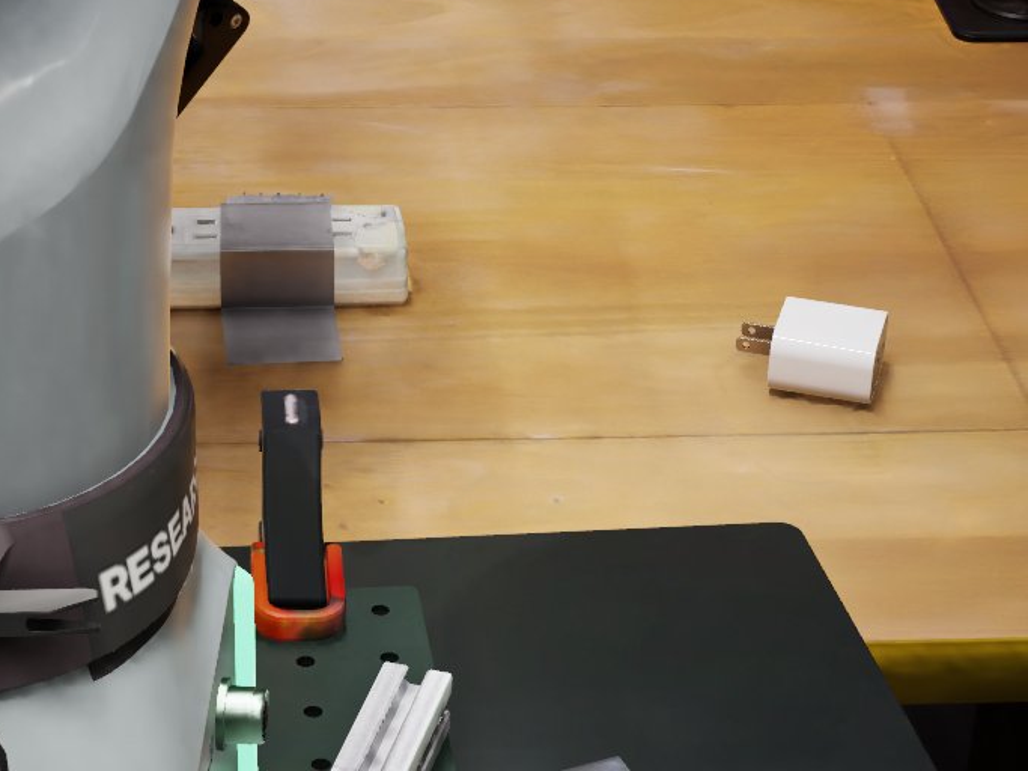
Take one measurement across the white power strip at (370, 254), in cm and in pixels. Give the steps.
True span ≈ 3.1 cm
Edges: (334, 256), (407, 252)
Span in the image = √((407 - 334)² + (256 - 252)²) = 73 px
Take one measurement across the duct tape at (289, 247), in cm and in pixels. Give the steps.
True span ≈ 4.8 cm
Edges: (219, 280), (334, 273)
Span in the image = √((334 - 219)² + (280 - 273)²) = 115 px
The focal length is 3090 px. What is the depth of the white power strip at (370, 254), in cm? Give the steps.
Depth = focal length · true span / span in the image = 3090 · 3.1 / 73 = 131.2 cm
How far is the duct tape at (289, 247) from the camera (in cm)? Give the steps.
Depth = focal length · true span / span in the image = 3090 · 4.8 / 115 = 129.0 cm
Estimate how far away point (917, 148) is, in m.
1.449
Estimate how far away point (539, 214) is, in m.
1.378
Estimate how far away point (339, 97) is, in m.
1.478
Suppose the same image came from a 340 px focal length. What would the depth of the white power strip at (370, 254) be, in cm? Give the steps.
Depth = focal length · true span / span in the image = 340 · 3.1 / 73 = 14.4 cm
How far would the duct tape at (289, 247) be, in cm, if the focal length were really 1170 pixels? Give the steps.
Depth = focal length · true span / span in the image = 1170 · 4.8 / 115 = 48.8 cm
